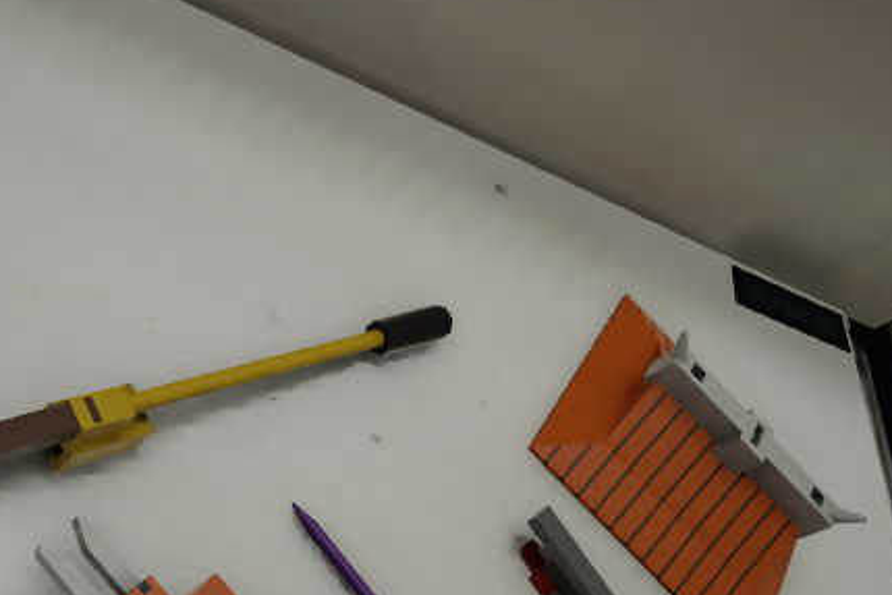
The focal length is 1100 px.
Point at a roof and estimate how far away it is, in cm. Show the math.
Position in the image: (708, 469)
Edges: (581, 362), (786, 571)
Apparent size = √((786 − 581)² + (571 − 362)²) = 293 px
True size ≈ 16.4 cm
Distance = focal length × true size / apparent size = 1100 × 16.4 / 293 = 61.6 cm
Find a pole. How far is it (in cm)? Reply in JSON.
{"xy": [119, 409], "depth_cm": 40.9}
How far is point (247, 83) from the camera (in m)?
0.566
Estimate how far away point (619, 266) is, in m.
0.663
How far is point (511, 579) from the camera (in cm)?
51.5
